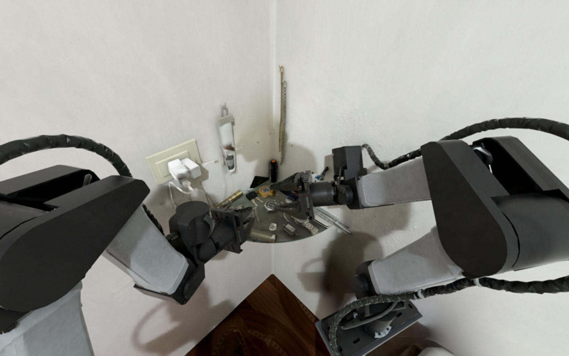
The distance between the lens and the white charger plug seen at (x=174, y=166) is 51.3 centimetres.
In this image, the depth of pixel (x=434, y=328) is roughly 63.5 centimetres.
The image puts pixel (x=206, y=324) at a depth of 104.0 centimetres.
Along the camera's viewing axis, pixel (x=375, y=23) is 41.1 centimetres out.
The distance between the lens and pixel (x=370, y=336) is 45.4 centimetres.
Pixel (x=413, y=158) appears at a camera distance of 32.4 centimetres.
Out of pixel (x=134, y=27) and pixel (x=231, y=38), closest to the camera is pixel (x=134, y=27).
Between pixel (x=231, y=38) and the white charger plug seen at (x=174, y=166), the distance is 30.0 centimetres.
